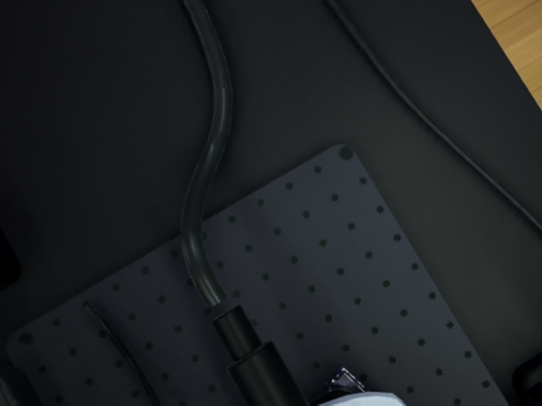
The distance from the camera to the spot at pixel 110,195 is 0.47 metres.
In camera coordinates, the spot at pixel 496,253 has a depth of 0.46 metres.
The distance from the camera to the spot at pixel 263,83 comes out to 0.47 metres.
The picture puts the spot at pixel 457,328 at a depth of 0.44 metres.
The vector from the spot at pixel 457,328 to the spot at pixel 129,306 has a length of 0.25 metres.
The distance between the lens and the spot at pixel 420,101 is 0.47 metres.
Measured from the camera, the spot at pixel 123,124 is 0.48 metres away.
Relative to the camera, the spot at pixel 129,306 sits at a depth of 0.45 metres.
